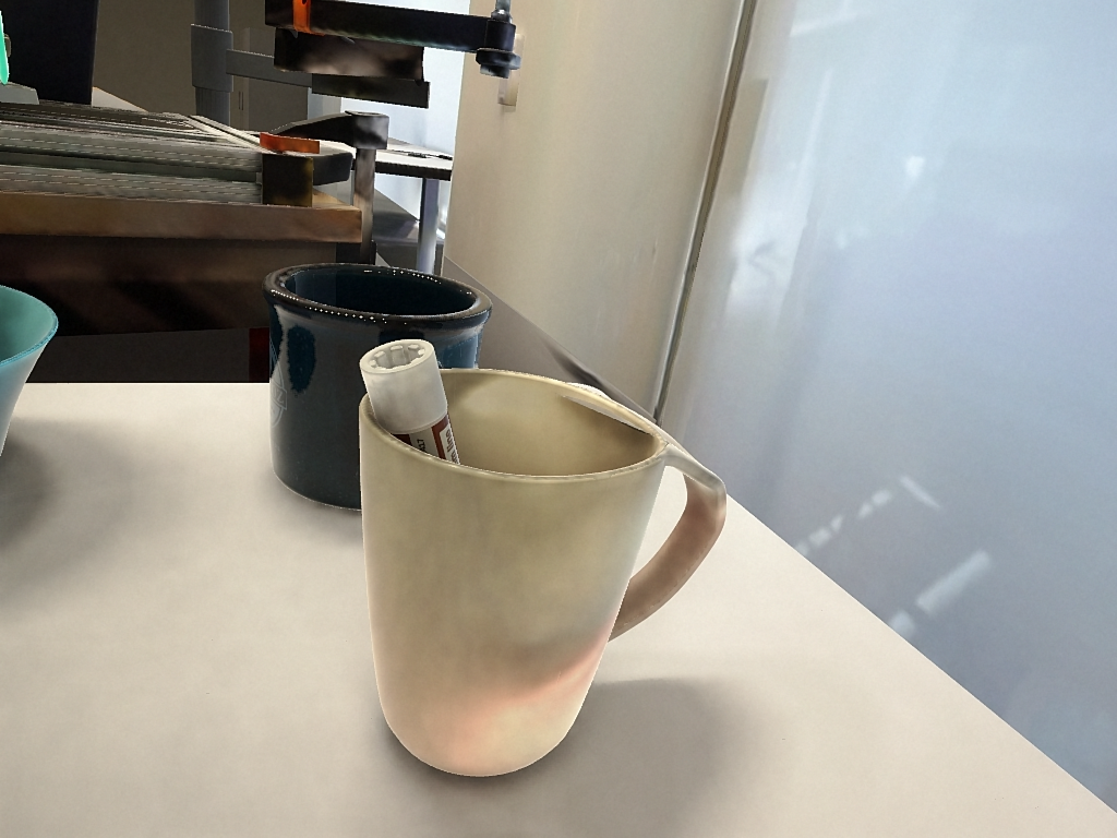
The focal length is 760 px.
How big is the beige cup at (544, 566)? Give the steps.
Real size ≈ 11.2 cm
Edge pixels: (540, 376), (548, 752)
Apparent size = √((548 − 540)² + (752 − 376)²) = 376 px
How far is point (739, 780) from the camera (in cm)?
23.2
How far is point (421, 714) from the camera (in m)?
0.204
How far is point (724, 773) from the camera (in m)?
0.234
